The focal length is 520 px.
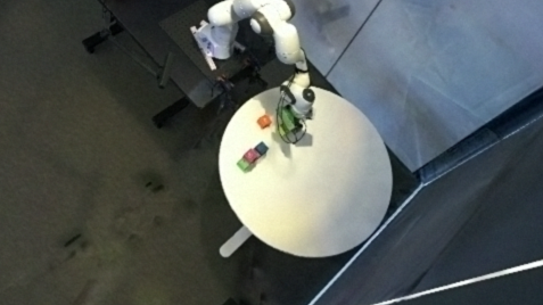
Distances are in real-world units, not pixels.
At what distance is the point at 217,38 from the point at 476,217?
5.048 feet

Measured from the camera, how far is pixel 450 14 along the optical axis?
9.190 feet

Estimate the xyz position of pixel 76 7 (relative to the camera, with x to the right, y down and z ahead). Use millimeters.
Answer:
(-1302, -977, 3680)

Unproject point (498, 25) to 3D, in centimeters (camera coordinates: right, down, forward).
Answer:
(117.0, -65.7, 262.1)

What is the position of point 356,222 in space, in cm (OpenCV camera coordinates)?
(46.5, 38.1, 280.3)

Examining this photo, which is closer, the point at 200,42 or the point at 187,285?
the point at 200,42

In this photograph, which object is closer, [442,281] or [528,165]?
[442,281]

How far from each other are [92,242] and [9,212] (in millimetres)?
480

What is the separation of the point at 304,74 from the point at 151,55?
0.82 meters

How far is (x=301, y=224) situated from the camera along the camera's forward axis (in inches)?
106.94

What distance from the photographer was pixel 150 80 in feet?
11.88

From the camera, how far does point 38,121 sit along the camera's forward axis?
3332mm

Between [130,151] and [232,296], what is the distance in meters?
1.11

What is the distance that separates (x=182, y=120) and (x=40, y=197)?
3.199 feet

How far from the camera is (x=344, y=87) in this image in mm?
3872

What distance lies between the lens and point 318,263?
343.9 centimetres

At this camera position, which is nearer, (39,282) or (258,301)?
(39,282)

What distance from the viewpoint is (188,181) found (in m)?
3.43

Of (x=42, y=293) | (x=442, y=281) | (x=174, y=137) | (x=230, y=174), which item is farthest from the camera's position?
(x=174, y=137)

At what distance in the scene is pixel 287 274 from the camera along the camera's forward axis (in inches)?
132.28

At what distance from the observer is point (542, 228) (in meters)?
1.46

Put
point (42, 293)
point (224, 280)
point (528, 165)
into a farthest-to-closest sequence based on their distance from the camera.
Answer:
point (224, 280)
point (42, 293)
point (528, 165)

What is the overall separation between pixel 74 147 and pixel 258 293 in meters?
1.45
